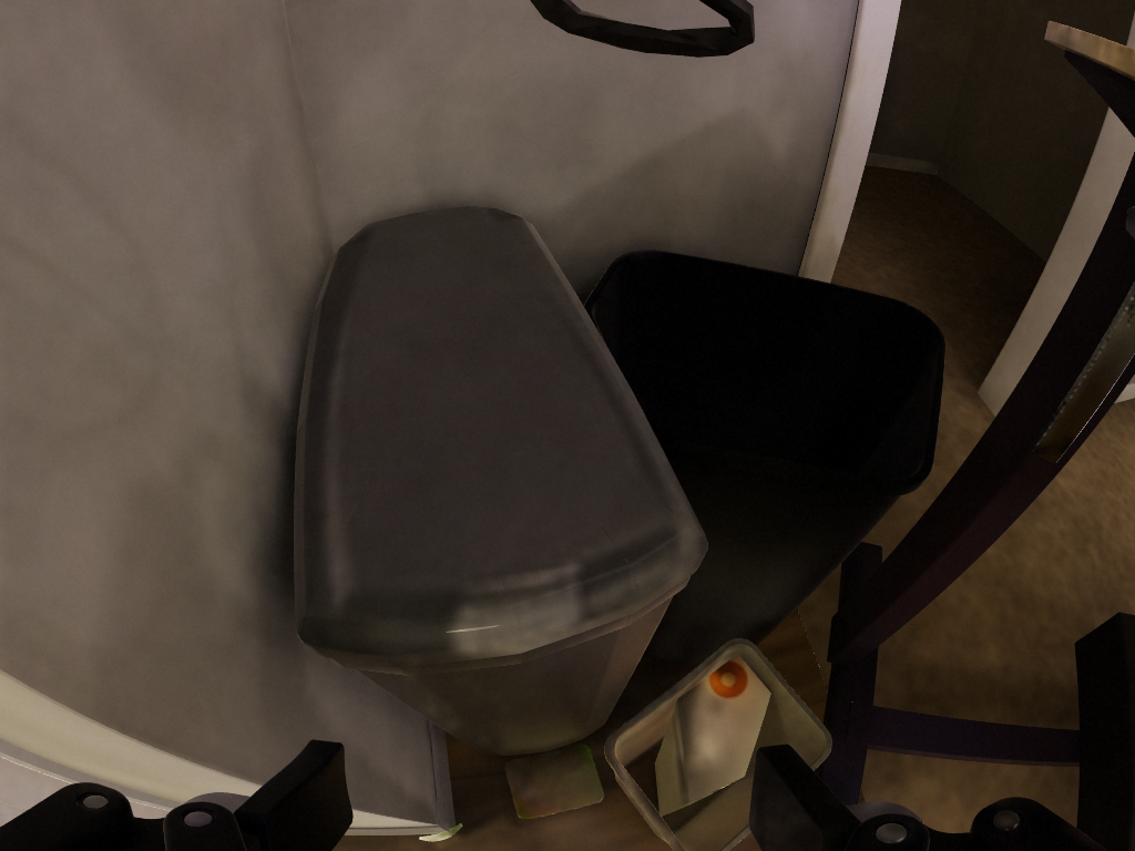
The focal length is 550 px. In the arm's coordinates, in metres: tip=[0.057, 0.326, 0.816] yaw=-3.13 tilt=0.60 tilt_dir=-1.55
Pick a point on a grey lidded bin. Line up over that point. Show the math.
Grey lidded bin: at (463, 489)
Spot straight below the gripper: (567, 825)
Gap right in the picture ≈ -0.054 m
Gap up in the picture ≈ 0.164 m
Picture right, in the arm's axes = (cos(yaw), sin(yaw)) = (cos(-3.13), sin(-3.13)) = (-1.000, -0.012)
Picture up, in the arm's axes = (-sin(yaw), cos(yaw)) = (0.012, -1.000)
Move = gap right * picture right + gap up * picture up = -0.054 * (-1.000, -0.012) + 0.164 * (0.012, -1.000) = (0.056, -0.163) m
New position = tip + move = (0.057, 0.326) + (0.056, -0.163) = (0.113, 0.163) m
Length of the move = sqrt(0.056^2 + (-0.163)^2) = 0.172 m
Lined up to begin with (within 0.02 m)? 0.172 >= 0.02, so no
